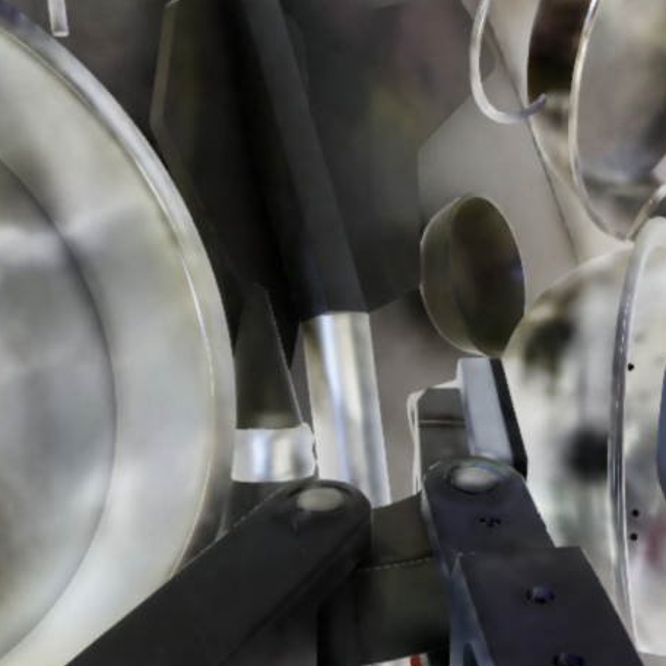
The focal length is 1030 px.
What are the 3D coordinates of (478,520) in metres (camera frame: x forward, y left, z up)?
(0.112, -0.016, -0.021)

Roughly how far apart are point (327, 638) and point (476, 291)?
0.555ft

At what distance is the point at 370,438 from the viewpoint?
0.18m

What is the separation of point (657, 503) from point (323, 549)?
16.3 cm

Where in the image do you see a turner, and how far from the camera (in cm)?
(357, 265), 21.5 cm

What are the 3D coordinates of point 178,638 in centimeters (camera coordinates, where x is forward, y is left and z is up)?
(9.4, 1.4, -2.8)

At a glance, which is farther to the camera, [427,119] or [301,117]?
[427,119]

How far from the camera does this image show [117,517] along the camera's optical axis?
152 mm

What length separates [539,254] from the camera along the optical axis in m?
0.31

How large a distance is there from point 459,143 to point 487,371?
139 millimetres

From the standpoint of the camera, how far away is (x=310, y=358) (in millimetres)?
180

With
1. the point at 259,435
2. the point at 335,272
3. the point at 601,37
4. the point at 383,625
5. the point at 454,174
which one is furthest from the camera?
the point at 454,174

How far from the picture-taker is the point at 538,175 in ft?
1.05

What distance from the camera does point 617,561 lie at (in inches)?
6.40

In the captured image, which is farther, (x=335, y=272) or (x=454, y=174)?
(x=454, y=174)

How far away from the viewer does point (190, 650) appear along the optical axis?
92mm

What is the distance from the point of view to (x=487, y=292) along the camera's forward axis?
0.27m

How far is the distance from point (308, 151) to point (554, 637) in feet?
0.40
